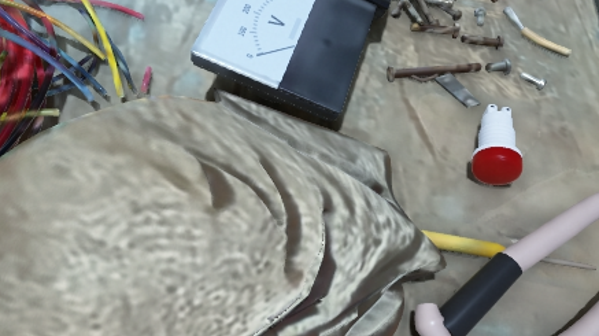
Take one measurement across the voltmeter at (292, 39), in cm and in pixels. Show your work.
Actual size ≈ 8.9 cm
Edges: (214, 5), (356, 68)
Apparent size = √((356 − 214)² + (68 − 5)²) = 155 px
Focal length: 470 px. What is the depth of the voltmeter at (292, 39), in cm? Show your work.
Depth = focal length × actual size ÷ apparent size = 470 × 8.9 ÷ 155 = 27.0 cm
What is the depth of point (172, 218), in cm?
19.8
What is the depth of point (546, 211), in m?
0.27
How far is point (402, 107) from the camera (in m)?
0.31
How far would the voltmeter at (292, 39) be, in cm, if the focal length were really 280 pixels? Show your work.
Depth = focal length × actual size ÷ apparent size = 280 × 8.9 ÷ 155 = 16.1 cm
